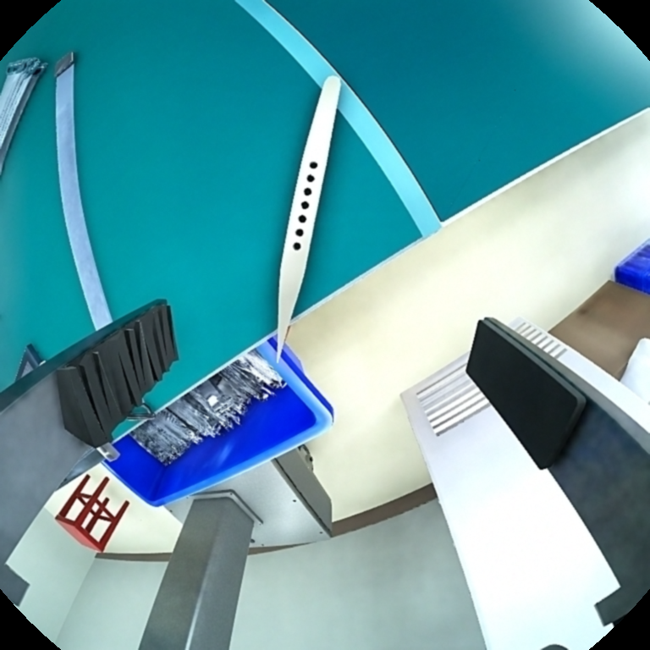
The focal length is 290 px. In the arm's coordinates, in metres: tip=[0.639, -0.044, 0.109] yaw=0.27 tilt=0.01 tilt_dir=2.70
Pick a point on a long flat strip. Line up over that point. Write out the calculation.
Long flat strip: at (68, 154)
Going straight down, the gripper lands at: (326, 299)
Gap right in the image ≈ -0.148 m
Gap up in the image ≈ 0.083 m
Image right, in the arm's axes = (cos(yaw), sin(yaw)) = (cos(0.27), sin(0.27)) = (0.964, 0.267)
Image up, in the arm's axes = (-sin(yaw), cos(yaw)) = (-0.267, 0.964)
Move = gap right · image right + gap up · image up = -0.148 · (0.964, 0.267) + 0.083 · (-0.267, 0.964) = (-0.165, 0.040) m
New position = tip + move = (0.639, -0.044) + (-0.165, 0.040) = (0.474, -0.004) m
Distance to move = √((-0.165)² + 0.040²) = 0.170 m
Lined up already (within 0.02 m)? 0.170 ≥ 0.02, so no
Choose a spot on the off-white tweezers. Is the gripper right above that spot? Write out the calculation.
Off-white tweezers: at (317, 154)
Going straight down, the gripper lands at: (326, 299)
Gap right in the image ≈ -0.007 m
Gap up in the image ≈ 0.062 m
Image right, in the arm's axes = (cos(yaw), sin(yaw)) = (cos(0.27), sin(0.27)) = (0.964, 0.267)
Image up, in the arm's axes = (-sin(yaw), cos(yaw)) = (-0.267, 0.964)
Move = gap right · image right + gap up · image up = -0.007 · (0.964, 0.267) + 0.062 · (-0.267, 0.964) = (-0.023, 0.058) m
New position = tip + move = (0.639, -0.044) + (-0.023, 0.058) = (0.616, 0.014) m
Distance to move = √((-0.023)² + 0.058²) = 0.062 m
Lined up (within 0.02 m)? 0.062 ≥ 0.02, so no
